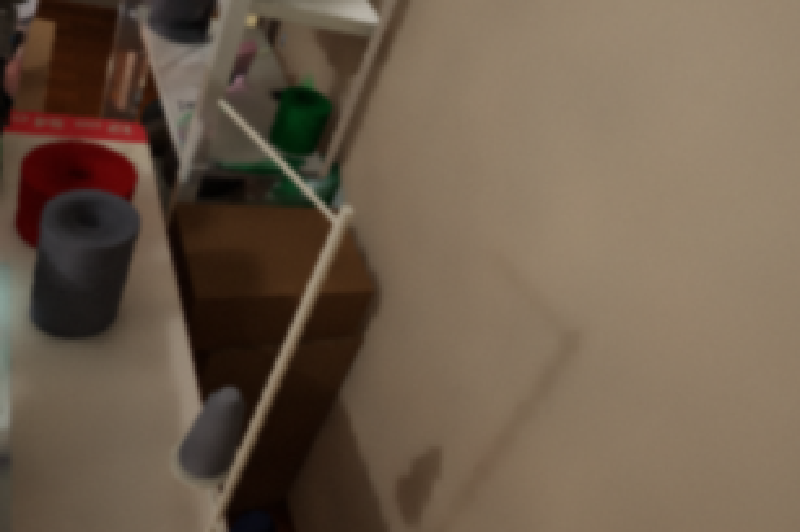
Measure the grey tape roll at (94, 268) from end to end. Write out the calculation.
Physical size ≈ 23.4 cm
Opposite edges: (67, 339), (97, 189)
Size in pixels = sqrt((97 - 67)^2 + (339 - 189)^2) = 153 px
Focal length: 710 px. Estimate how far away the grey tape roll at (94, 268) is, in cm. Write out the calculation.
Distance from the camera = focal length * physical size / size in pixels = 710 * 23.4 / 153 = 108.6 cm
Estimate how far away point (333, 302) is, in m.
1.446
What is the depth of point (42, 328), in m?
1.085
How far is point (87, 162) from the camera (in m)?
1.236
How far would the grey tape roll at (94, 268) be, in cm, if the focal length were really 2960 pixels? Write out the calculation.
Distance from the camera = focal length * physical size / size in pixels = 2960 * 23.4 / 153 = 452.7 cm
